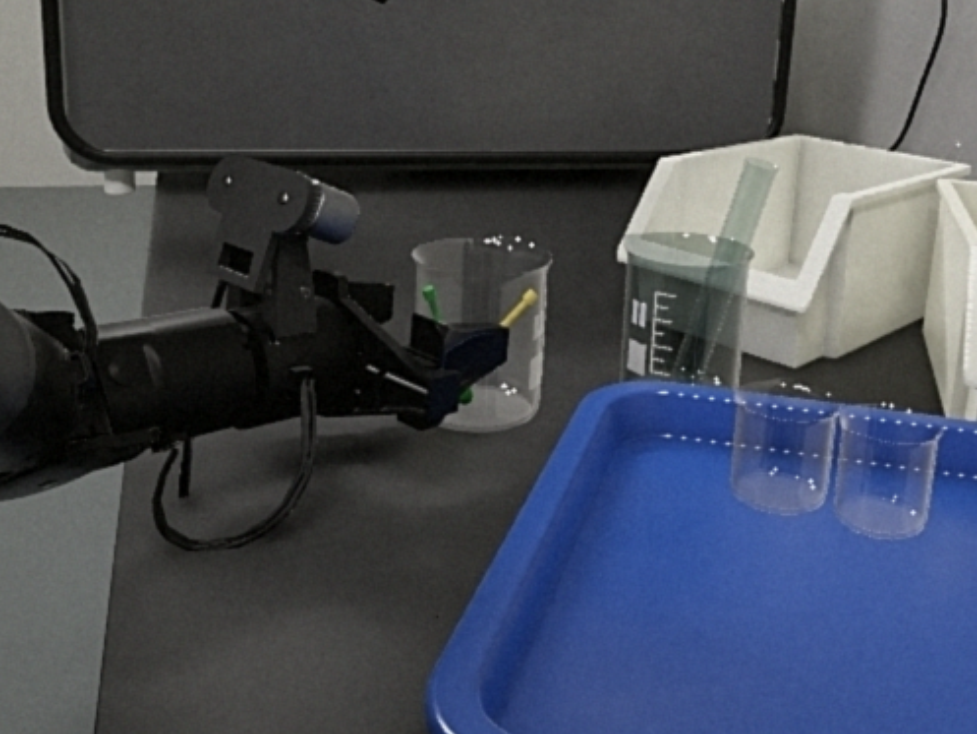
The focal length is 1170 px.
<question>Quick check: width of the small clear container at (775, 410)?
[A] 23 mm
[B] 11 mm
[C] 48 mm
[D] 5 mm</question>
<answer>C</answer>
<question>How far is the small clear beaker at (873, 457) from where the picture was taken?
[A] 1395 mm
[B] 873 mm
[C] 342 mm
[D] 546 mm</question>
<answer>D</answer>
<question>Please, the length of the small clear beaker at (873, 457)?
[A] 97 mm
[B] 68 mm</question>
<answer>B</answer>
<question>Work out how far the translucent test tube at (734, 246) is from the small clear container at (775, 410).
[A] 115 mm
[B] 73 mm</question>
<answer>A</answer>
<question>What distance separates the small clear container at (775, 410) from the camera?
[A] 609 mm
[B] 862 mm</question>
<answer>A</answer>
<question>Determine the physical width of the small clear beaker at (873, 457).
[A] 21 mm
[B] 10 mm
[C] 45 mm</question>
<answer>C</answer>
